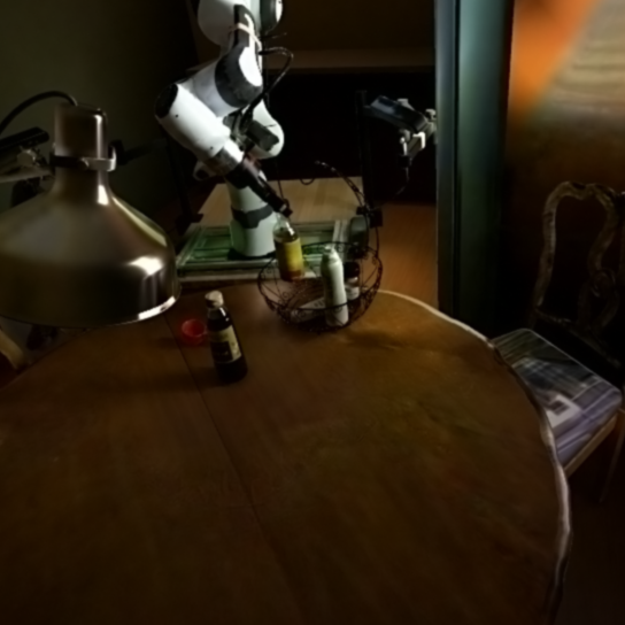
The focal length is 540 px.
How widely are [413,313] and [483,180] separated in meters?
0.681

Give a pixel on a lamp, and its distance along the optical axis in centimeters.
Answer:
[115, 259], 52.7 centimeters

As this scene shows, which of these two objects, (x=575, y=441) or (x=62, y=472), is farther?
(x=575, y=441)

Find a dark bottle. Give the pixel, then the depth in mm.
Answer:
(226,356), 1157 mm

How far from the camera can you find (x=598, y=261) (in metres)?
1.473

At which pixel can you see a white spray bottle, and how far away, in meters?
[330, 275], 1.212 meters

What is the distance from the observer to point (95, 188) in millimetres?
540

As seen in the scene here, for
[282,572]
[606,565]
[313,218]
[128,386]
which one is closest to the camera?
[282,572]

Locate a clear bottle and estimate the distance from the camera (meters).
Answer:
(283, 246), 1.267 meters

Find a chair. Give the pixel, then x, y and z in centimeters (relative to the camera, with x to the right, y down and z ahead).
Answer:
(578, 423), at (68.7, 28.5, 136.6)

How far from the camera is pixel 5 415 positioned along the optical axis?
4.008 feet

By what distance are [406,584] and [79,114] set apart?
0.727m

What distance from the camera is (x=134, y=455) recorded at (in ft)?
3.530

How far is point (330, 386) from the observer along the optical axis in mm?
1153

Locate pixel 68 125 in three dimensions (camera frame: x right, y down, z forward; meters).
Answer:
(-0.219, -0.170, 0.504)

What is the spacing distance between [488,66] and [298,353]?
1029mm

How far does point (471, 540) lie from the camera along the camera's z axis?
834 millimetres

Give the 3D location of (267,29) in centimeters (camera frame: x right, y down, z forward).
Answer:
(-11.2, -71.7, 134.4)

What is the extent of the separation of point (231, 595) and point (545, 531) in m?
0.476

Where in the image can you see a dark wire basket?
(282, 316)

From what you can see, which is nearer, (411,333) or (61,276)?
(61,276)

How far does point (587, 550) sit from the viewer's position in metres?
1.556

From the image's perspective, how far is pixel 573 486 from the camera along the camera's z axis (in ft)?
5.665
